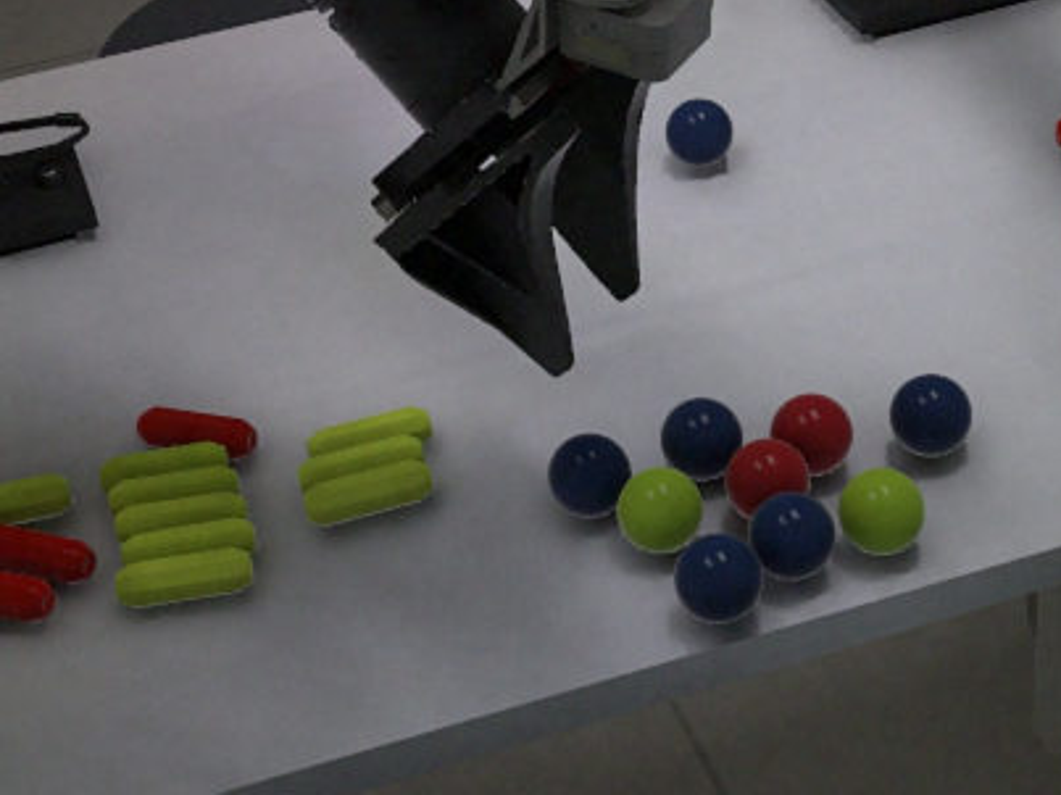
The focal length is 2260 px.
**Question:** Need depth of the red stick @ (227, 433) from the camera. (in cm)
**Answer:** ~94.5 cm.

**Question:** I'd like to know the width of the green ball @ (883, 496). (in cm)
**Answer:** ~3.4 cm.

